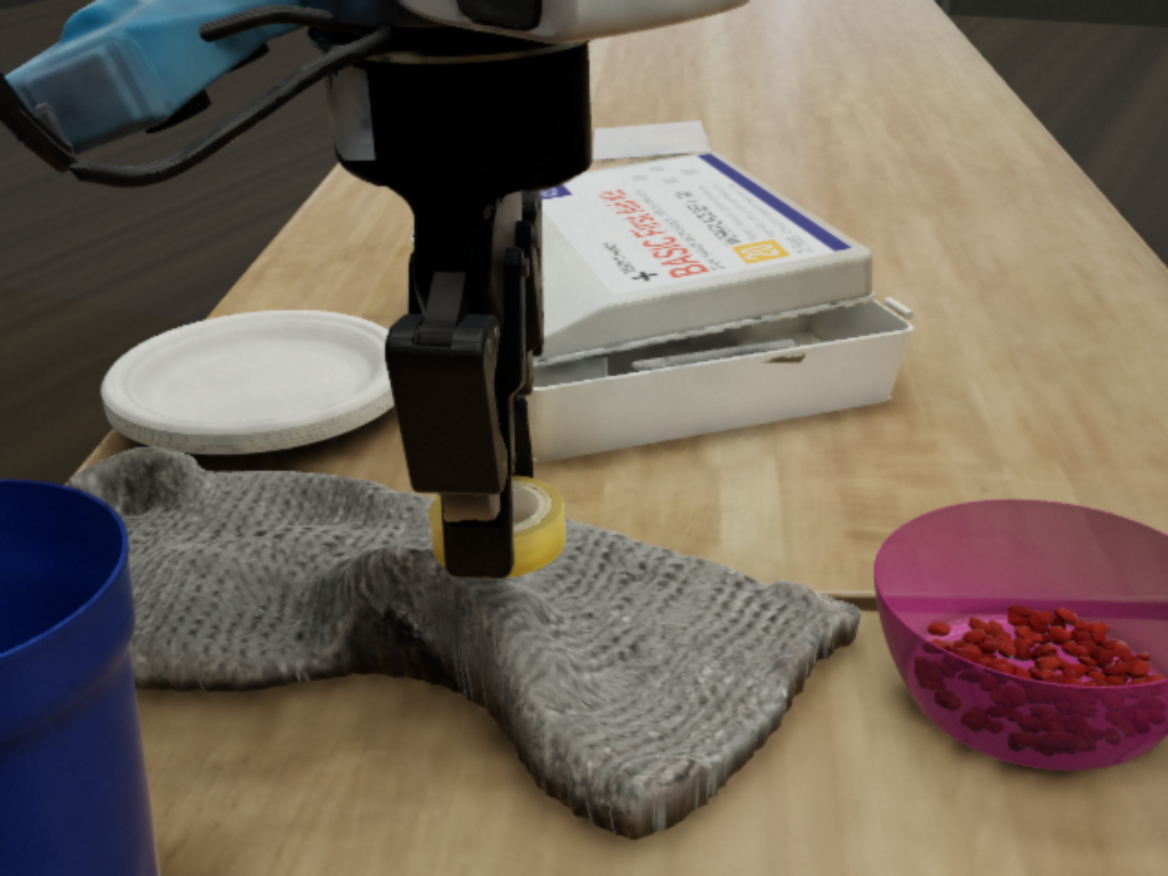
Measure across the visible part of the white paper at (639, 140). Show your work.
Actual size ≈ 9.9 cm
Edges: (593, 144), (706, 136)
Size in the image = sqrt((706 - 593)^2 + (144 - 136)^2) = 113 px
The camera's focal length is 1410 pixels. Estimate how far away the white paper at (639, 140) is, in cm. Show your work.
Distance = focal length * actual size / size in the image = 1410 * 9.9 / 113 = 123.5 cm
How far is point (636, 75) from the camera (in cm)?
143.3
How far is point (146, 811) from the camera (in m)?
0.340
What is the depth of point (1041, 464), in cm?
65.8
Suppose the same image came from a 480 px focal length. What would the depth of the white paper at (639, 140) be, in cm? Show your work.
Distance = focal length * actual size / size in the image = 480 * 9.9 / 113 = 42.1 cm
